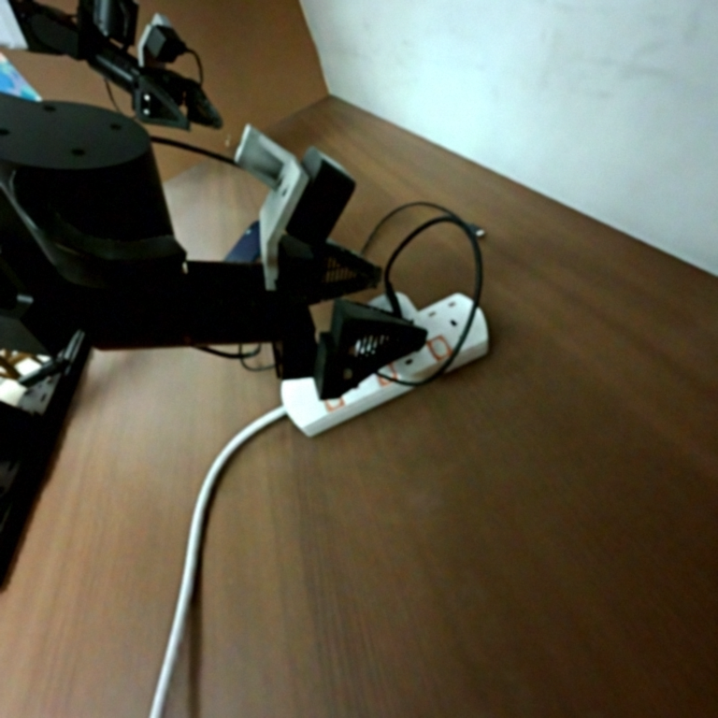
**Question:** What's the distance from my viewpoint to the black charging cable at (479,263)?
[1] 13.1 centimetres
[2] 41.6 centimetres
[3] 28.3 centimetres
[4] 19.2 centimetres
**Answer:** [4] 19.2 centimetres

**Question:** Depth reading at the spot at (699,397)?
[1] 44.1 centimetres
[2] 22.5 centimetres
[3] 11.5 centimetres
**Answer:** [2] 22.5 centimetres

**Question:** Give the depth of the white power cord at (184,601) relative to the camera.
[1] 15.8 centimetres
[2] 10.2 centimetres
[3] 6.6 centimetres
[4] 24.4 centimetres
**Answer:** [4] 24.4 centimetres

